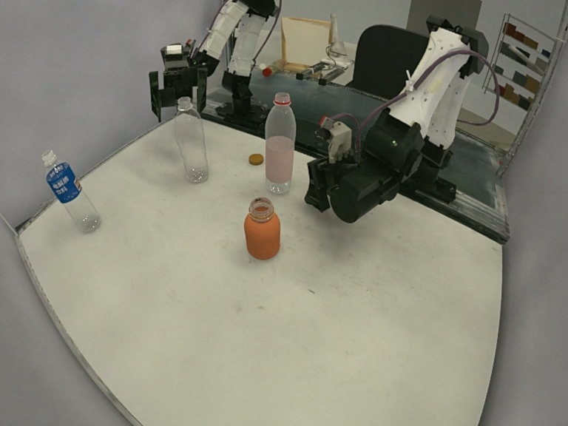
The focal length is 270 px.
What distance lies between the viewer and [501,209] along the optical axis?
60.4cm

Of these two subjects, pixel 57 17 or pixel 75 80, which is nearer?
pixel 57 17

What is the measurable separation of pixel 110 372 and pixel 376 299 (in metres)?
0.481

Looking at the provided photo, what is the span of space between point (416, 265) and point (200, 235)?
0.446 m

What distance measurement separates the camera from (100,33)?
20.67 inches

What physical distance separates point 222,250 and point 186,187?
0.214 meters

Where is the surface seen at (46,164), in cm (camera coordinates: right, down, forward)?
(-46.7, -9.5, 36.9)

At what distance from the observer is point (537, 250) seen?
0.384m

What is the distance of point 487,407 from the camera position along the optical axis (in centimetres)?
29.4

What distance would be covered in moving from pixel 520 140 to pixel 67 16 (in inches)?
55.24

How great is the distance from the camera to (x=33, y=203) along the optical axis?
56.1 centimetres

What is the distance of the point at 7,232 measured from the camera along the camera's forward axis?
0.453 metres

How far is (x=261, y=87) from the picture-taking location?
1044 mm

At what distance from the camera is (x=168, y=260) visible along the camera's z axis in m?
0.477

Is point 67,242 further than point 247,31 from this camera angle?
No

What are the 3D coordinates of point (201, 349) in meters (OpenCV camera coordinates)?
(-0.131, 0.217, 0.369)

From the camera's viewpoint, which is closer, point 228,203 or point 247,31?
point 228,203
